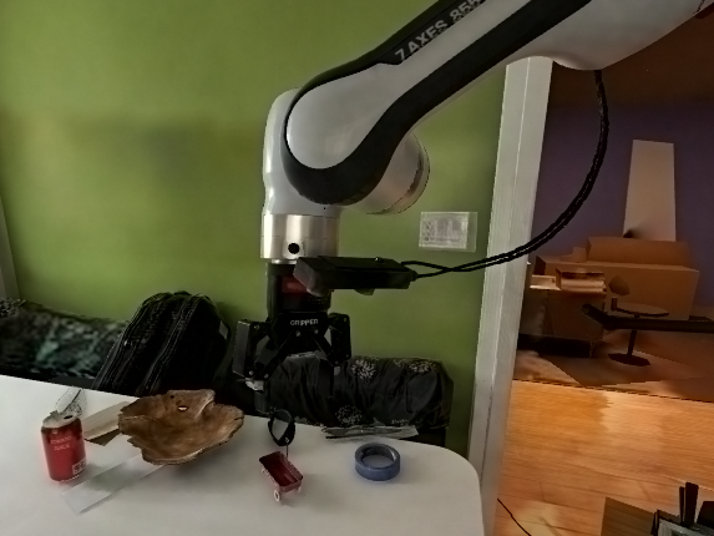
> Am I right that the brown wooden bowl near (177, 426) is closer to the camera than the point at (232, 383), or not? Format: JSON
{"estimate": true}
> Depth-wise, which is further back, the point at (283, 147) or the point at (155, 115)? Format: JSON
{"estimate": "point at (155, 115)"}
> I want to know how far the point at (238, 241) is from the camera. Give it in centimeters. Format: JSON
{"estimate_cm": 156}
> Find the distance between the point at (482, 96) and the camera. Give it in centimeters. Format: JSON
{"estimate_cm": 129}
